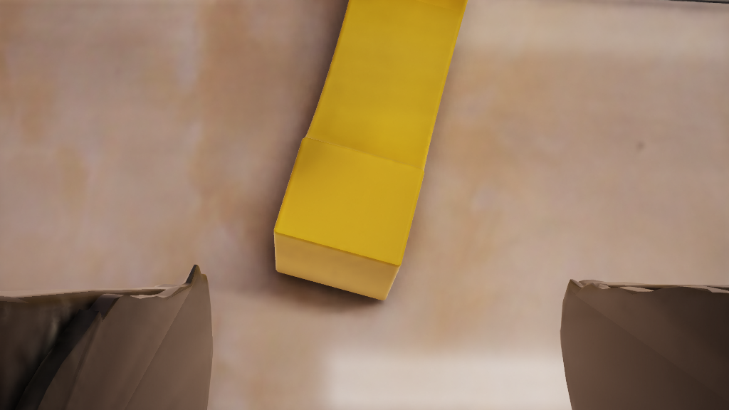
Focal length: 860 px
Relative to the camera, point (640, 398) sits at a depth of 8.9 cm.
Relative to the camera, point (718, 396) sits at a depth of 7.0 cm.
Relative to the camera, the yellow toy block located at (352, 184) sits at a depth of 15.4 cm.
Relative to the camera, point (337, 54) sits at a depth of 17.3 cm.
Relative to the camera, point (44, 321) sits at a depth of 6.2 cm.
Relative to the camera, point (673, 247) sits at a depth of 18.4 cm.
